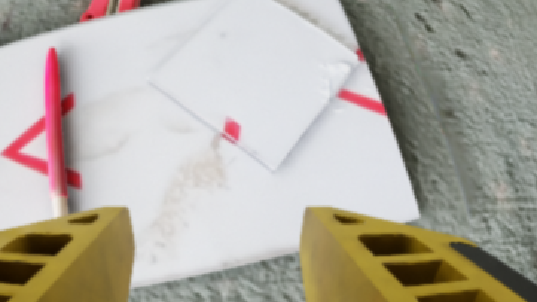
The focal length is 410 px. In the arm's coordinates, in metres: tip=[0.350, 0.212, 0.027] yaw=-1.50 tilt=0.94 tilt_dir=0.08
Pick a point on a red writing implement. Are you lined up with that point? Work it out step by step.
Red writing implement: pixel (49, 121)
Going straight down, the gripper lands at: (224, 280)
Offset right in the image: about -0.097 m
Offset up in the image: about 0.082 m
Image right, in the arm's axes = (cos(yaw), sin(yaw)) = (cos(-1.50), sin(-1.50)) = (0.071, -0.997)
Image up, in the arm's axes = (-sin(yaw), cos(yaw)) = (0.997, 0.071)
Move = offset right * image right + offset up * image up = -0.097 * (0.071, -0.997) + 0.082 * (0.997, 0.071) = (0.075, 0.103) m
Goal = tip + move = (0.350, 0.212) + (0.075, 0.103) = (0.425, 0.315) m
Length of the move = sqrt(0.075^2 + 0.103^2) = 0.127 m
Lined up (within 0.02 m)? 0.127 >= 0.02, so no
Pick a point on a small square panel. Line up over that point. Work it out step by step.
Small square panel: pixel (267, 95)
Going straight down, the gripper lands at: (224, 280)
Offset right in the image: about 0.024 m
Offset up in the image: about 0.099 m
Image right, in the arm's axes = (cos(yaw), sin(yaw)) = (cos(-1.50), sin(-1.50)) = (0.071, -0.997)
Image up, in the arm's axes = (-sin(yaw), cos(yaw)) = (0.997, 0.071)
Move = offset right * image right + offset up * image up = 0.024 * (0.071, -0.997) + 0.099 * (0.997, 0.071) = (0.100, -0.017) m
Goal = tip + move = (0.350, 0.212) + (0.100, -0.017) = (0.450, 0.195) m
Length of the move = sqrt(0.100^2 + (-0.017)^2) = 0.101 m
Lined up before the move (within 0.02 m)? 0.101 >= 0.02, so no
